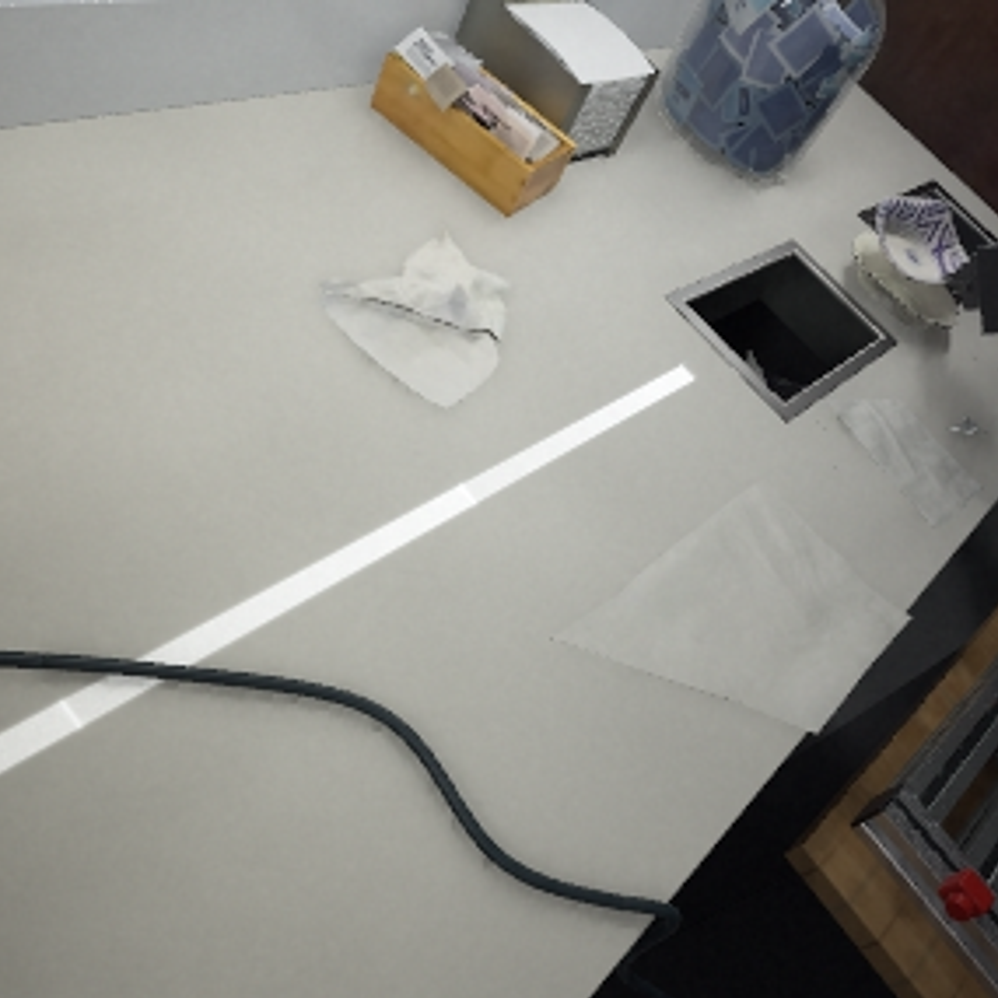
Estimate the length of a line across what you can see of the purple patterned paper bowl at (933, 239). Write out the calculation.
True size: about 11.5 cm
Edges: (903, 196), (936, 283)
Size in pixels = sqrt((936 - 903)^2 + (283 - 196)^2) = 93 px
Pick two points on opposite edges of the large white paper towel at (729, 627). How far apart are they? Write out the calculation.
True size: about 18.2 cm
Edges: (658, 560), (826, 719)
Size in pixels = sqrt((826 - 658)^2 + (719 - 560)^2) = 231 px
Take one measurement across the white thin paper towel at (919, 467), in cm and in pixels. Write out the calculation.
True size: about 16.2 cm
Edges: (855, 399), (960, 510)
Size in pixels = sqrt((960 - 855)^2 + (510 - 399)^2) = 153 px
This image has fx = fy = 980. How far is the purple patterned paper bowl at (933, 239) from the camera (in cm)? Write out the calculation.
Depth = focal length * true size / size in pixels = 980 * 11.5 / 93 = 121.2 cm
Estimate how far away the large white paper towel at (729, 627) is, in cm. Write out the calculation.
Depth = focal length * true size / size in pixels = 980 * 18.2 / 231 = 77.2 cm
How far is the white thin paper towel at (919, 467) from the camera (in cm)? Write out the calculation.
Depth = focal length * true size / size in pixels = 980 * 16.2 / 153 = 103.8 cm
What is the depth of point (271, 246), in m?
0.805
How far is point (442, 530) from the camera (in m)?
0.717
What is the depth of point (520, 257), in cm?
94.9
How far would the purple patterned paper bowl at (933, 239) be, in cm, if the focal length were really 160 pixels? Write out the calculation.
Depth = focal length * true size / size in pixels = 160 * 11.5 / 93 = 19.8 cm
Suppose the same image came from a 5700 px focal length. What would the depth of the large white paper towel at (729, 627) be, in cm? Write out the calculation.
Depth = focal length * true size / size in pixels = 5700 * 18.2 / 231 = 449.1 cm
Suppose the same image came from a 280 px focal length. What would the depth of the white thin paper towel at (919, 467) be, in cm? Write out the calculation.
Depth = focal length * true size / size in pixels = 280 * 16.2 / 153 = 29.6 cm
